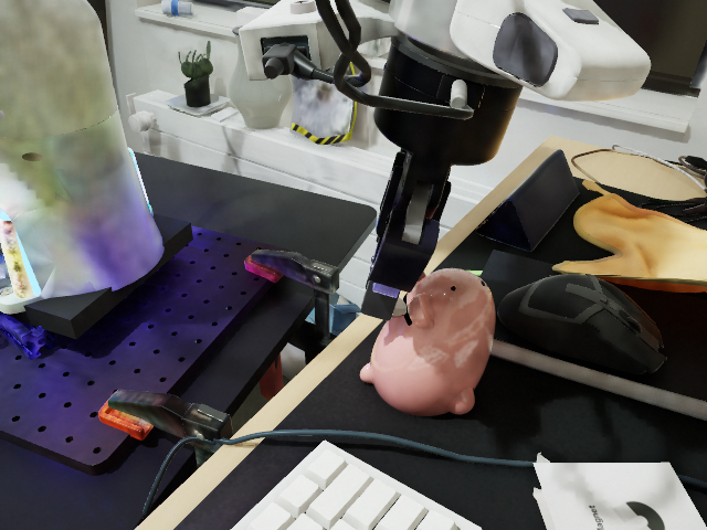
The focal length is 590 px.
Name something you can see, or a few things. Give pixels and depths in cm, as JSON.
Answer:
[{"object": "dark triangular case", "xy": [541, 203], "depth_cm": 65.0}, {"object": "yellow cloth", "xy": [611, 222], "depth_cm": 66.5}, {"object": "dark cable", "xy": [497, 462], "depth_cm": 39.6}, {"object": "potted cactus", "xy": [199, 84], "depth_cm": 138.6}, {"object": "black computer mouse", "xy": [566, 325], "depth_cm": 44.9}]

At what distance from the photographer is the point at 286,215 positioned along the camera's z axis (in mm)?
732

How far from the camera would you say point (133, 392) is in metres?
0.442

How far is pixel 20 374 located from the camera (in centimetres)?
48.3

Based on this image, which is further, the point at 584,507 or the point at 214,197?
the point at 214,197

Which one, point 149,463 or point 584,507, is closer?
point 584,507

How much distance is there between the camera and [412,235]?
1.014 feet

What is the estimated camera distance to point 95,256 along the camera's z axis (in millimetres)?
497

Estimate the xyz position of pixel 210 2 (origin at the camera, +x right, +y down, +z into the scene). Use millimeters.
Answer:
(-372, -683, 1536)

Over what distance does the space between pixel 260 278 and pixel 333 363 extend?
0.159m

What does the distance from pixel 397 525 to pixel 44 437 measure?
274 millimetres

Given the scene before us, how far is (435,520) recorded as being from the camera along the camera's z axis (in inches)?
12.67

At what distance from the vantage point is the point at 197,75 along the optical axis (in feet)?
4.523

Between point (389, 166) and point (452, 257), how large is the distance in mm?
608

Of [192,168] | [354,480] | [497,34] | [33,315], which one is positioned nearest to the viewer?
[497,34]

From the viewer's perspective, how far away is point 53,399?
1.519 ft

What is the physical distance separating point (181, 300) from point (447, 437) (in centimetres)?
29.1

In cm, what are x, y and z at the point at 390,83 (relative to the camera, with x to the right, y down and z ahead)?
(2.0, -9.6, 31.2)
